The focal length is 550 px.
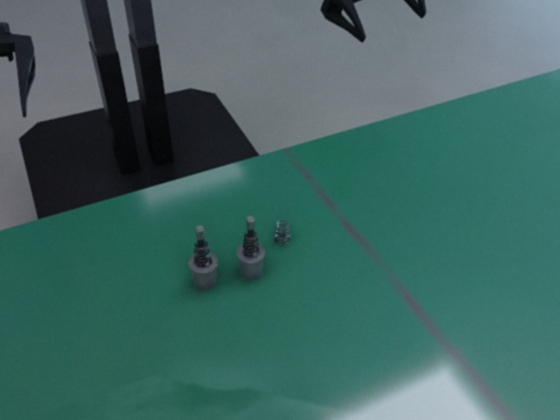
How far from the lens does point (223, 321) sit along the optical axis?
0.561 m

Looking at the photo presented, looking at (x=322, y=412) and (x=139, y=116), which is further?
(x=139, y=116)

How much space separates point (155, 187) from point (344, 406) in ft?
1.195

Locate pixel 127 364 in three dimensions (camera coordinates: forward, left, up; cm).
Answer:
(52.3, 14.5, -14.8)

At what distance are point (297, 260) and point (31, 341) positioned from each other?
0.286 metres

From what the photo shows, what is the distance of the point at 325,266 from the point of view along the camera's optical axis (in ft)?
2.027

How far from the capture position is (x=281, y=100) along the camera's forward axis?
220.0 centimetres

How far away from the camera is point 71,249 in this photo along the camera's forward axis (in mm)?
625

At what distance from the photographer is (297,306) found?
57.7 centimetres

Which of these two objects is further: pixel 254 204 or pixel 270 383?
pixel 254 204

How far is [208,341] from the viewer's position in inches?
21.42

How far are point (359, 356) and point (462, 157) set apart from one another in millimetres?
363

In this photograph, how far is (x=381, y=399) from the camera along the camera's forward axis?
1.658 ft

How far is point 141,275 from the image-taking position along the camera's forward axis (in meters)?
0.600

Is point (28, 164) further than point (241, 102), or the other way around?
point (241, 102)

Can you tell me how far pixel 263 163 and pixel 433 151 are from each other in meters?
0.240

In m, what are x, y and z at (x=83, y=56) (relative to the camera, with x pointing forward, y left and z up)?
(2.402, 0.859, 0.673)
